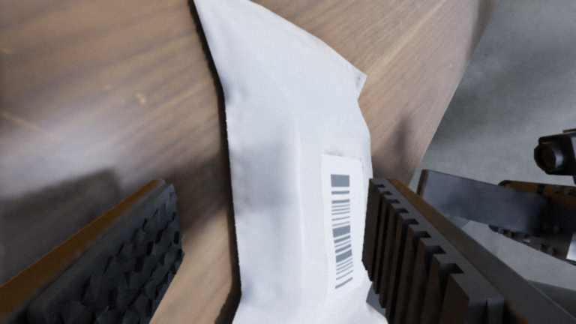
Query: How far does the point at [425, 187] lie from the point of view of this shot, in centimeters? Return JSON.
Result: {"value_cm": 17}
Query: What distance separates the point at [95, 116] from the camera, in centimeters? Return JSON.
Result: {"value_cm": 9}
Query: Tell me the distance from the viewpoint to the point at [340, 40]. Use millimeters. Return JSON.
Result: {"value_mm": 182}
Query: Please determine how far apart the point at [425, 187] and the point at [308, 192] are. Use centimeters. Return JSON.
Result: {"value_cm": 9}
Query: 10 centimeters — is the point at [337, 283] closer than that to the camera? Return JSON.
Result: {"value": false}
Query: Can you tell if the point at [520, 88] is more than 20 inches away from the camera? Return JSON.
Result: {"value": true}
